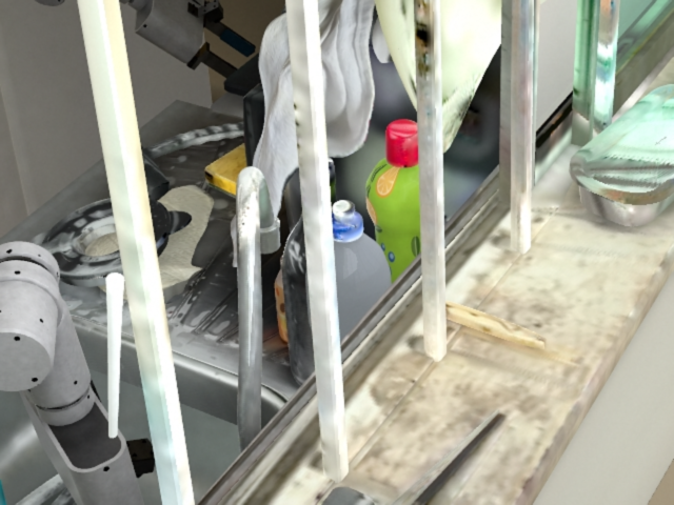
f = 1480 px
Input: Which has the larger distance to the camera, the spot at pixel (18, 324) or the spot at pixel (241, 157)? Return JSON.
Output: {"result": "spot at pixel (241, 157)"}
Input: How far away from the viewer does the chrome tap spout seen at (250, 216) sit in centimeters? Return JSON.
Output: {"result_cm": 96}
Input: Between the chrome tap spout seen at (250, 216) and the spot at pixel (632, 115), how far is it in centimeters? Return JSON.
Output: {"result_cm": 32}
